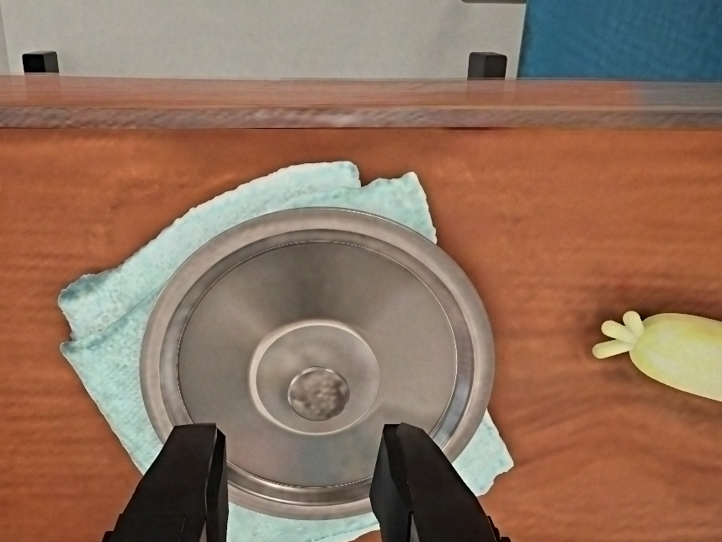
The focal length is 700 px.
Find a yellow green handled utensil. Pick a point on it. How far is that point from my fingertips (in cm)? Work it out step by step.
Where the fingertips would meet: pixel (302, 460), depth: about 17.4 cm
Yellow green handled utensil: pixel (695, 344), depth: about 18.4 cm
Forward = object depth - fingertip depth = 18.4 - 17.4 = 1.0 cm
Right of the fingertips: about 10.3 cm
Down from the fingertips: about -2.8 cm
Total distance = sqrt(forward^2 + right^2 + down^2) = sqrt(1.0^2 + 10.3^2 + (-2.8)^2) = 10.7 cm
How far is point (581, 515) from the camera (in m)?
0.229
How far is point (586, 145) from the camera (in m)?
0.182
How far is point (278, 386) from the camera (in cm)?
19.8
